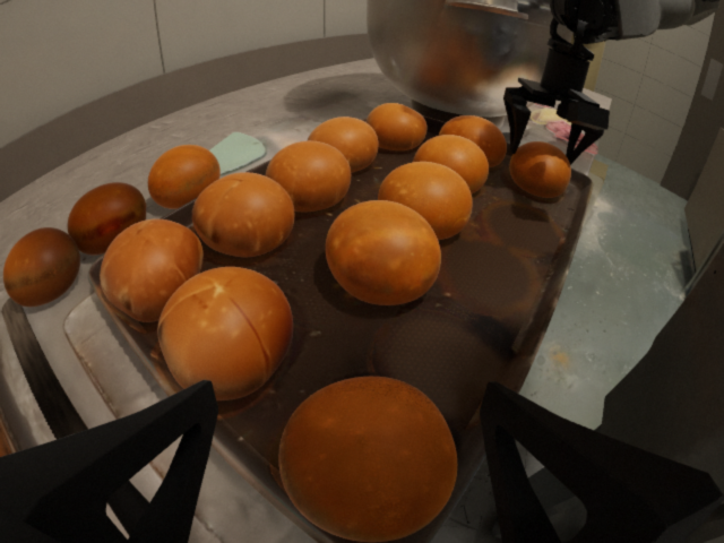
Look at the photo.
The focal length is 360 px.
Q: Which sits closer to the camera, the orange baked bun located at (362, 253) or the spot at pixel (260, 35), in this frame?
A: The orange baked bun located at (362, 253).
Q: Looking at this photo, what's the depth of the long knife located at (27, 350)? Answer in cm. No need to be exact.
A: Approx. 23 centimeters.
Q: Next, the distance between the long knife located at (27, 350) and the green dough scraper located at (229, 152). Answer in cm. No need to be exact.
A: Approx. 41 centimeters.
Q: Using depth, how far is the spot at pixel (455, 18) from the orange baked bun located at (362, 253)? Answer in cm. No need to be exact.
A: Approx. 40 centimeters.
